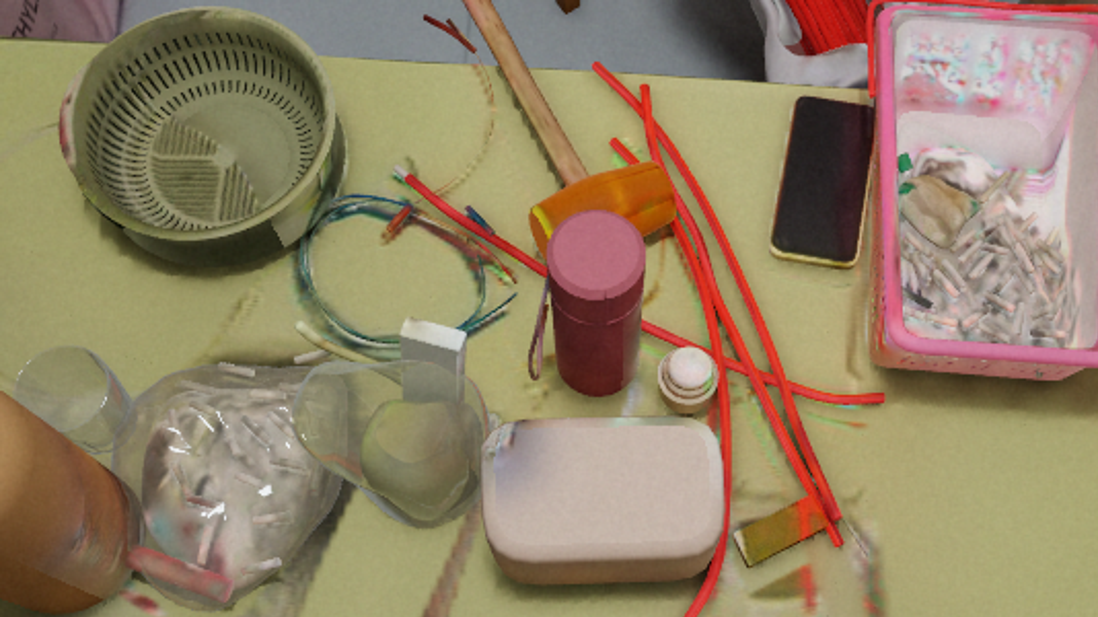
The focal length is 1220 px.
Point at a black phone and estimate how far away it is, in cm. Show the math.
Pixel: (823, 219)
Edge pixels: (781, 175), (867, 189)
Span in the image = √((867 − 781)² + (189 − 175)²) = 87 px
Physical span ≈ 7.9 cm
Distance = focal length × physical span / span in the image = 1220 × 7.9 / 87 = 110.8 cm
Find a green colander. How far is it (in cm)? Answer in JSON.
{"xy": [212, 138], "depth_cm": 110.7}
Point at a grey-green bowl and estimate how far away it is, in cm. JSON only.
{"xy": [235, 253], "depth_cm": 105.2}
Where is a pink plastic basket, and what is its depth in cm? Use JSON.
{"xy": [1051, 85], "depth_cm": 111.9}
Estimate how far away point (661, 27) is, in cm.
175.3
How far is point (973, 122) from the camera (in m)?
1.142
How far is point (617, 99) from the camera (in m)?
1.147
